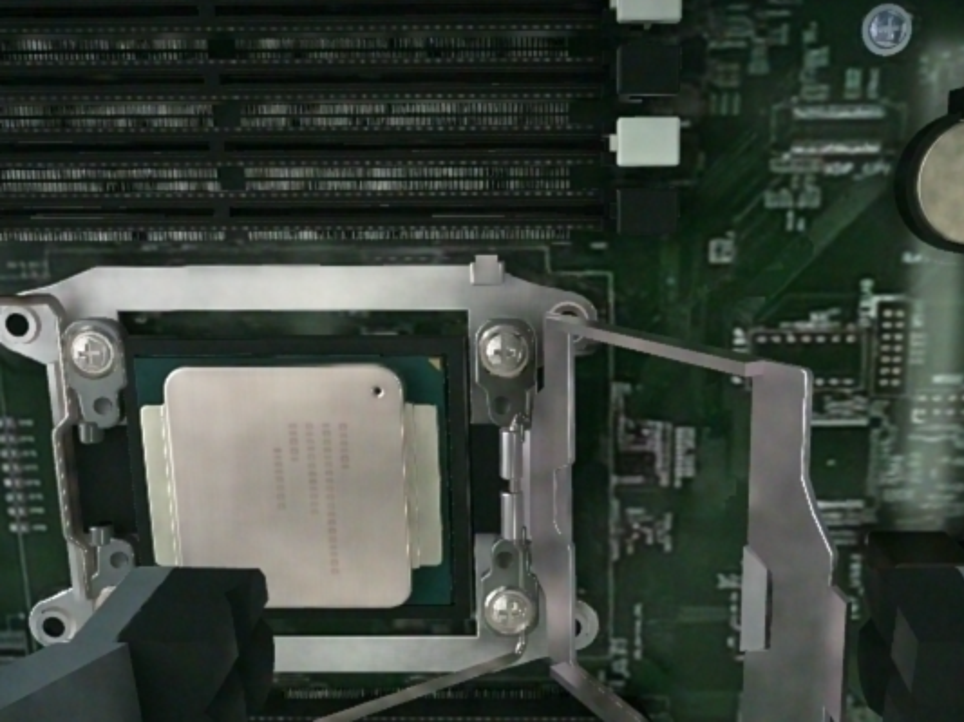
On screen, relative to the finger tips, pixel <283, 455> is higher.
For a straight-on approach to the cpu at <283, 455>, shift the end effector 48 millimeters left and 1 millimeter up.
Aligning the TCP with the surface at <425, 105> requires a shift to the left.
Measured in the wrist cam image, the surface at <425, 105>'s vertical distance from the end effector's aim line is 57 millimeters up.
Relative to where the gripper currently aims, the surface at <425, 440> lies 24 millimeters left and 3 millimeters up.
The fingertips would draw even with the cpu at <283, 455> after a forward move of 43 millimeters.
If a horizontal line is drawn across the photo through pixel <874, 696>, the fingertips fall above it.
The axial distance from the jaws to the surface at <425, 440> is 45 millimeters.
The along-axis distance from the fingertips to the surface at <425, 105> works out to 58 millimeters.
